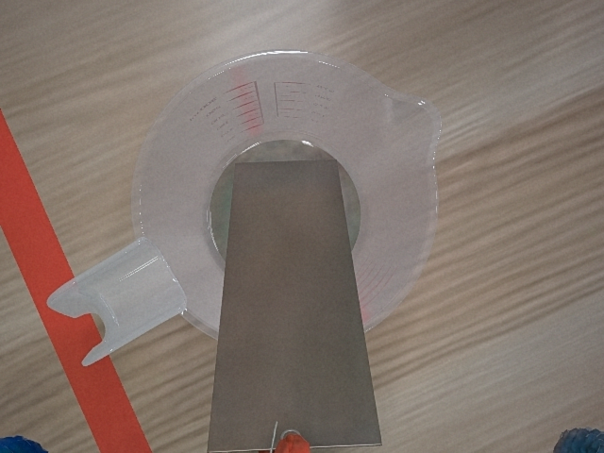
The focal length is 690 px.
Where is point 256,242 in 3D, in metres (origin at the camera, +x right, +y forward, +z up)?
(-0.016, 0.249, -0.006)

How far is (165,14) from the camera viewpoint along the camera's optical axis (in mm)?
303

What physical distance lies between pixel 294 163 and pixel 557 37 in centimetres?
13.0

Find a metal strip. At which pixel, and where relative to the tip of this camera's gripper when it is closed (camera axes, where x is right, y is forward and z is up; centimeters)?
(297, 260), offset (-0.1, 10.7, 2.5)

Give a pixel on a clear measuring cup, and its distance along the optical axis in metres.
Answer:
[297,96], 0.251 metres

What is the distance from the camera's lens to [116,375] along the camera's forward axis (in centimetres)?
29.7

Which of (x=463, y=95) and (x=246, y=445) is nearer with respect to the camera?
(x=246, y=445)

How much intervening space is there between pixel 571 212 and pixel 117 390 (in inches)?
8.33

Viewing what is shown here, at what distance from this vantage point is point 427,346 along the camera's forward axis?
30.1 centimetres

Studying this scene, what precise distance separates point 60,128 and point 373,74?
0.453ft

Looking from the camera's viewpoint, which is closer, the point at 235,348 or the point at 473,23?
the point at 235,348

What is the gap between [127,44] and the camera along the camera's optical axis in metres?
0.303

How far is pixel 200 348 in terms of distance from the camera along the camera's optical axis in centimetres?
29.9

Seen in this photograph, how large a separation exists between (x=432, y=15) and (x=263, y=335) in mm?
174

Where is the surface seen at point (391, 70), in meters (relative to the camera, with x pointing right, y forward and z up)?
(0.039, 0.305, 0.069)

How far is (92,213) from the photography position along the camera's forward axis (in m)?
0.300

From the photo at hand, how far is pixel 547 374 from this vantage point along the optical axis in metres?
0.302

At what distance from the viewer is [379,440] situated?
17.4cm
